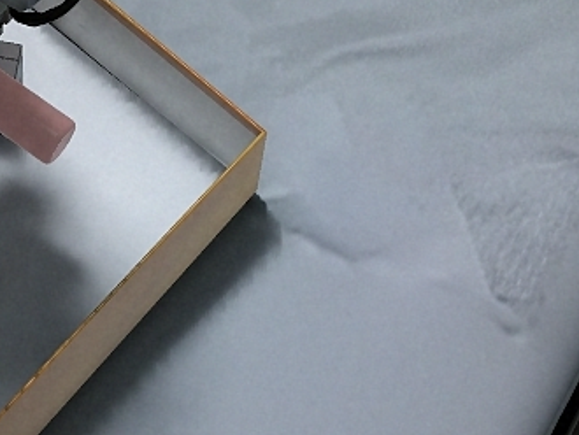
Q: So how far away from us is the pink cylindrical gadget at pixel (21, 127) in this picture? Roughly is fine. Say it as you would aloud.
A: Seven feet.
Q: How much distance separates the camera from point (34, 71)? Roughly is fine. Say it as you would aloud.
A: Eight feet.
Q: Where along the depth axis is point (57, 293), counting from the camera? Roughly is fine. Say it as you would aloud.
A: Eight feet.
Q: What is the depth value of point (142, 274)? Roughly is fine. Say it as you would aloud.
A: Seven feet.
Q: Along the viewing direction, how far away is point (85, 379)? Roughly is fine. Say it as you would aloud.
A: Eight feet.
